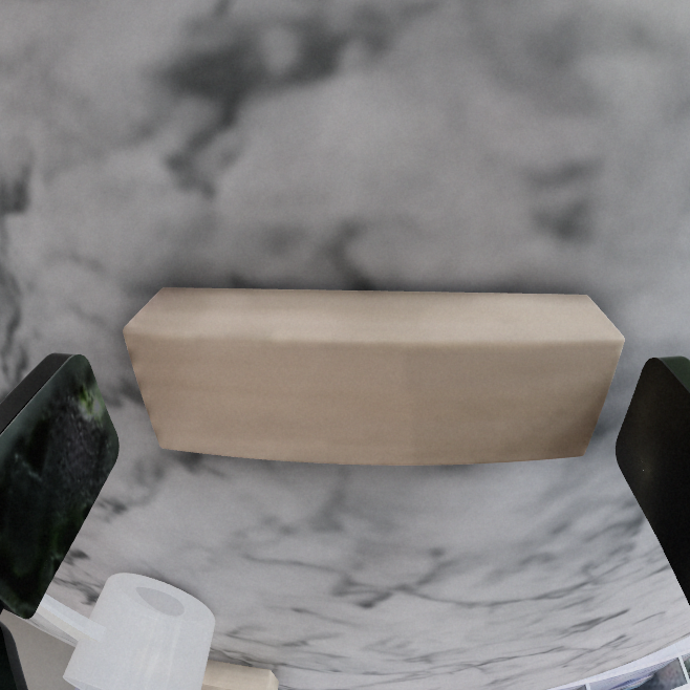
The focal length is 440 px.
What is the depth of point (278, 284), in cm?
7.2
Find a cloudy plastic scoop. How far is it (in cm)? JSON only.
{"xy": [128, 632], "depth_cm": 9.6}
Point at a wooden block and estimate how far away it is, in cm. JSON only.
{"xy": [345, 378], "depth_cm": 6.1}
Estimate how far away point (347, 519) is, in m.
0.10
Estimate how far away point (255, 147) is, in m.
0.06
